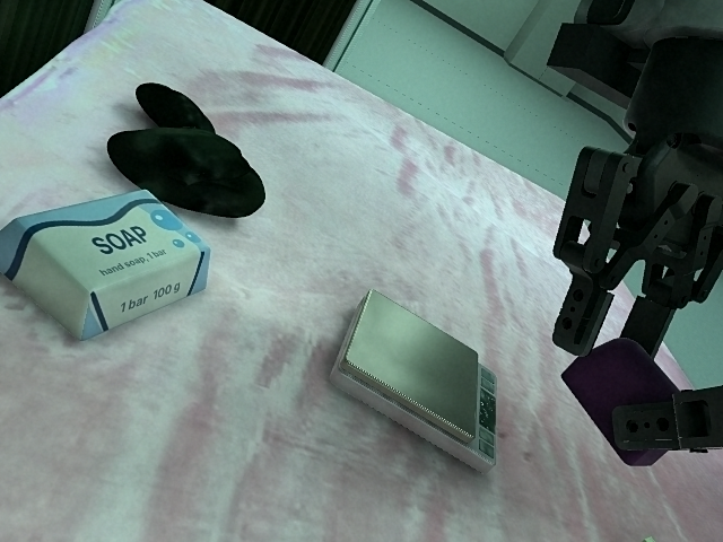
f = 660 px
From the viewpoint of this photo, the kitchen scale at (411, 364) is 0.430 meters away.
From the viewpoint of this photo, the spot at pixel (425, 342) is 0.460 meters away.
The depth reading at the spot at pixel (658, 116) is 0.332 meters.
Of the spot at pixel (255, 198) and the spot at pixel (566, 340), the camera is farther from the spot at pixel (255, 198).
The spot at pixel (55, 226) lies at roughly 0.335 meters from the camera.
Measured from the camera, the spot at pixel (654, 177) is 0.330 meters away.
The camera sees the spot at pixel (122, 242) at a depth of 0.352 meters.
